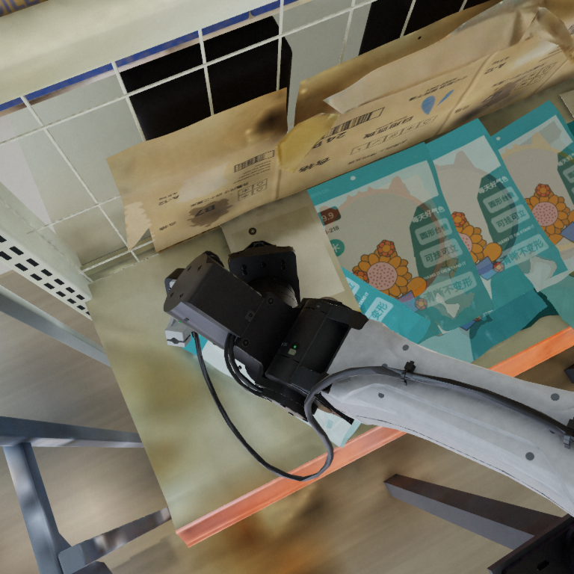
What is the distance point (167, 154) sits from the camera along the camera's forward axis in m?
0.423

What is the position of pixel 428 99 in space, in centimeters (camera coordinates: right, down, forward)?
(14.6, -19.4, 56.8)

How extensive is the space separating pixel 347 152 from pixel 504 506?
57.7 centimetres

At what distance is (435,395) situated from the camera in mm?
317

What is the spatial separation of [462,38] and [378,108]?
118mm

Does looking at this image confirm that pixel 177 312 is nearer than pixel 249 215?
Yes

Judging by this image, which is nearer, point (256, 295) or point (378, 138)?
point (256, 295)

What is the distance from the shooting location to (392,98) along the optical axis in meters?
0.521

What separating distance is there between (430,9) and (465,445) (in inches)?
16.14

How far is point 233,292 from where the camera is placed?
1.359 feet

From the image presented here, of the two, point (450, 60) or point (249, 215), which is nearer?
point (450, 60)

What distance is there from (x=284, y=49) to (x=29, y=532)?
0.515 m

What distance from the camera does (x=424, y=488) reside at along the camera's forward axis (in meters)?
1.180

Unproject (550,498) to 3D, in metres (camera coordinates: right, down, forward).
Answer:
(0.135, 0.108, 0.281)

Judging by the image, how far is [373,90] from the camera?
0.420m

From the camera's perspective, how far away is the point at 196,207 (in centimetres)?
57.3

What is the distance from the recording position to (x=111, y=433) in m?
0.888

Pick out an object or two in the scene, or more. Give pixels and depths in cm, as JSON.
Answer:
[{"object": "brown packaging", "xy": [347, 129], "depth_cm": 54.8}, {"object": "grey metal stand", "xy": [22, 439], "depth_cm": 56.1}]
